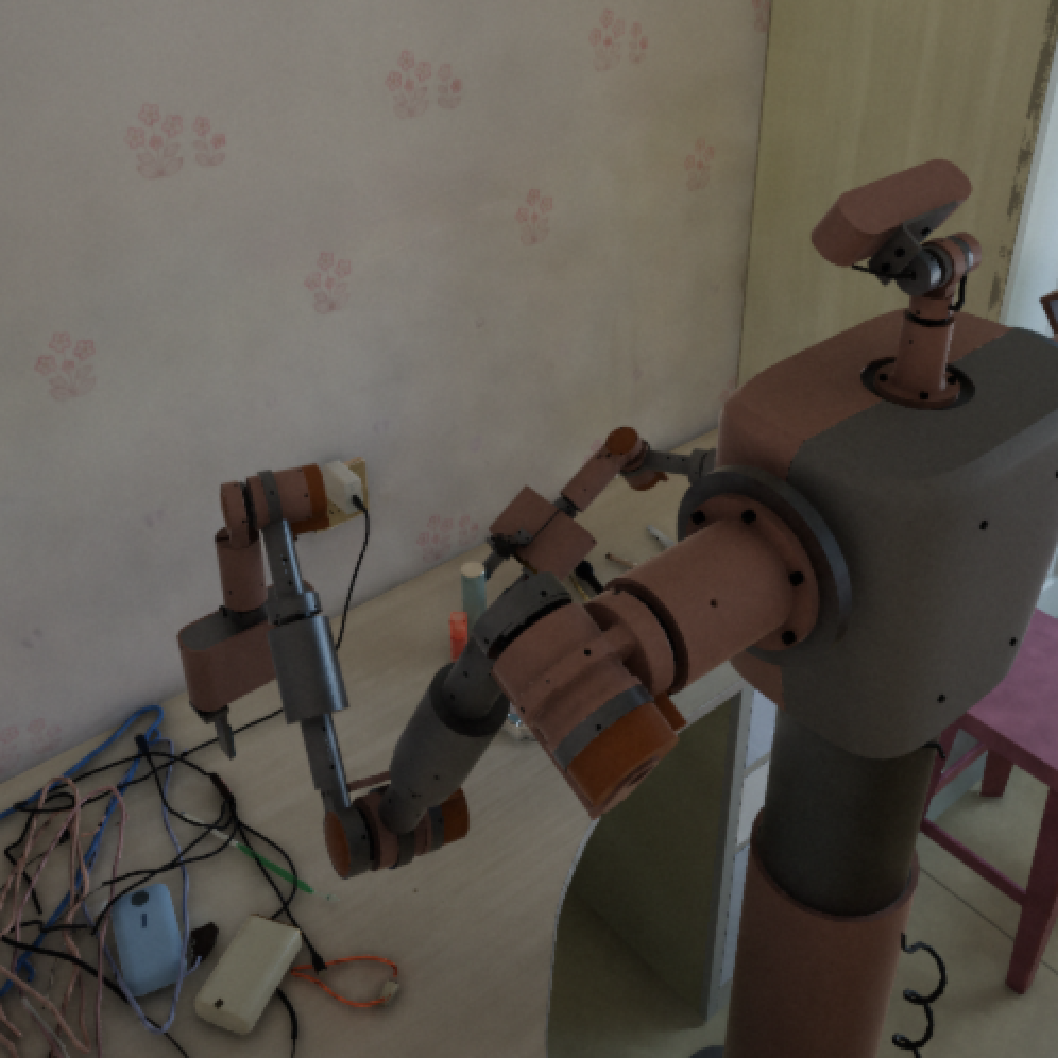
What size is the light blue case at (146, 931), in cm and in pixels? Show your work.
Physical span ≈ 10.5 cm
Edges: (138, 890), (158, 987)
Span in the image = √((158 − 138)² + (987 − 890)²) = 99 px
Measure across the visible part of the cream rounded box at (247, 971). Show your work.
Physical span ≈ 6.2 cm
Edges: (223, 957), (275, 988)
Span in the image = √((275 − 223)² + (988 − 957)²) = 61 px
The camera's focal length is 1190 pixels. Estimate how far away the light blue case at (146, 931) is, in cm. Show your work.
Depth = focal length × physical span ÷ span in the image = 1190 × 10.5 ÷ 99 = 126.2 cm
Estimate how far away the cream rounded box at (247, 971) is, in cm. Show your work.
Depth = focal length × physical span ÷ span in the image = 1190 × 6.2 ÷ 61 = 121.0 cm
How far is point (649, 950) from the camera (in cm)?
203.9
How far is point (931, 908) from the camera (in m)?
2.145
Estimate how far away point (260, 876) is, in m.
1.329
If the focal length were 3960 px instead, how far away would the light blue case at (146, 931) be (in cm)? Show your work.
Depth = focal length × physical span ÷ span in the image = 3960 × 10.5 ÷ 99 = 420.0 cm
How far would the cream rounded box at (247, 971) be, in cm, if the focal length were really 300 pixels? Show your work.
Depth = focal length × physical span ÷ span in the image = 300 × 6.2 ÷ 61 = 30.5 cm
